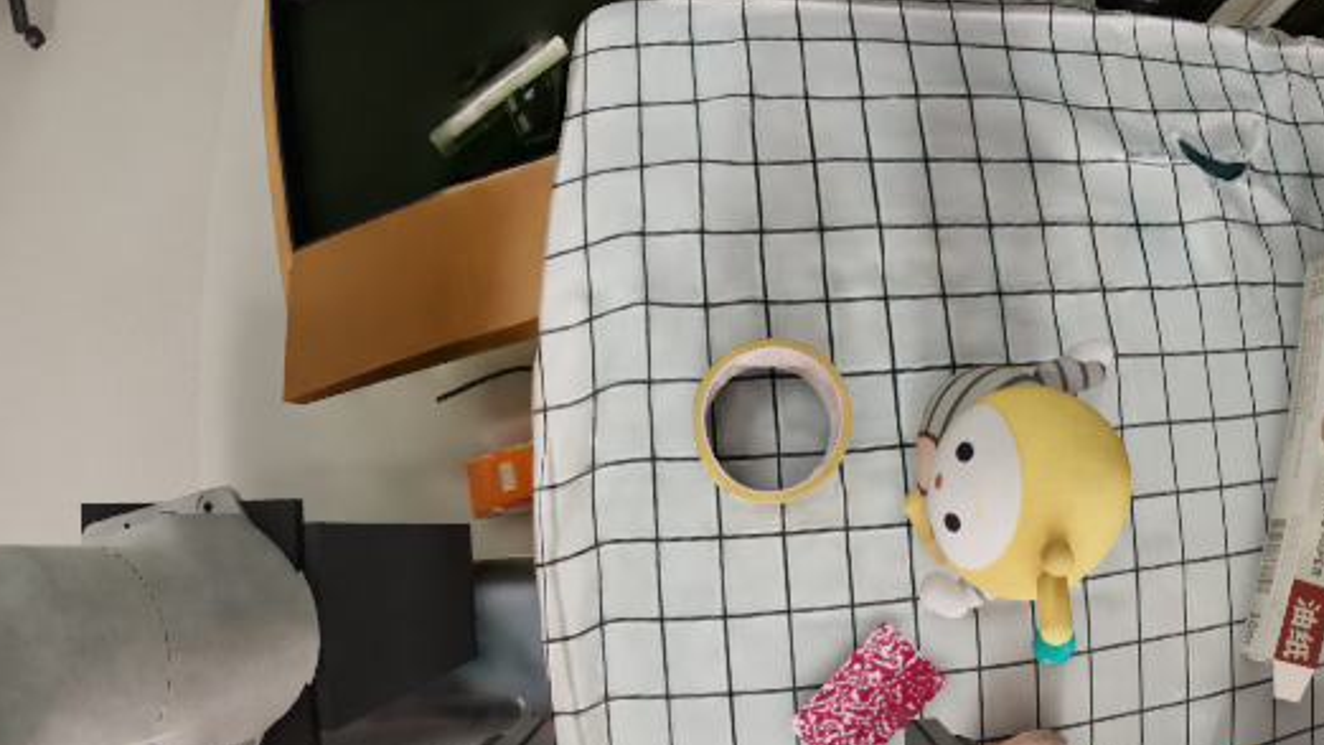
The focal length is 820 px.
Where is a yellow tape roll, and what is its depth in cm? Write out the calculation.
Location: (819, 367)
Endpoints: (771, 338), (771, 502)
Span in the image = 502 − 338 = 164 px
Actual span ≈ 8.9 cm
Depth = focal length × actual span / span in the image = 820 × 8.9 / 164 = 44.5 cm
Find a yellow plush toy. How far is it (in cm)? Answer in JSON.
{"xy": [1038, 456], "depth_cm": 34.2}
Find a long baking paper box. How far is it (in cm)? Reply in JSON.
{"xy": [1320, 464], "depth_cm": 44.5}
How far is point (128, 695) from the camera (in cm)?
29.2
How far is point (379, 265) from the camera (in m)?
0.795
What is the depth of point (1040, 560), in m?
0.344
